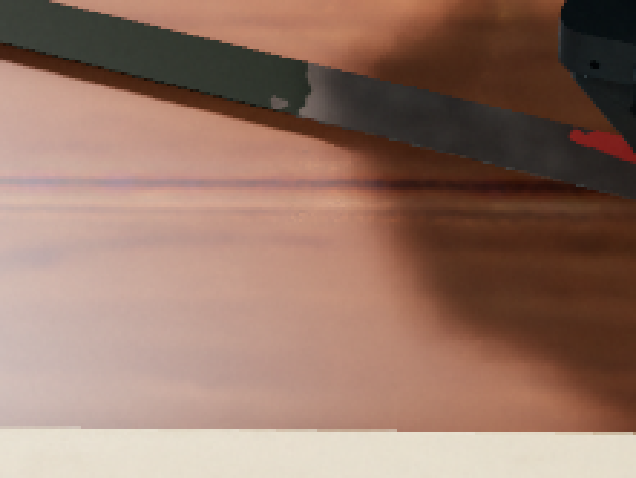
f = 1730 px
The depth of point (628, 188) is 19.3 in.
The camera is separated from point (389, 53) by 21.1 in.
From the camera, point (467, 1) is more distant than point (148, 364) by 3.0 in.
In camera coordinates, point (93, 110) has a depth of 20.9 in.
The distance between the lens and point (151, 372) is 18.5 in.
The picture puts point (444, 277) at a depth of 19.0 in.
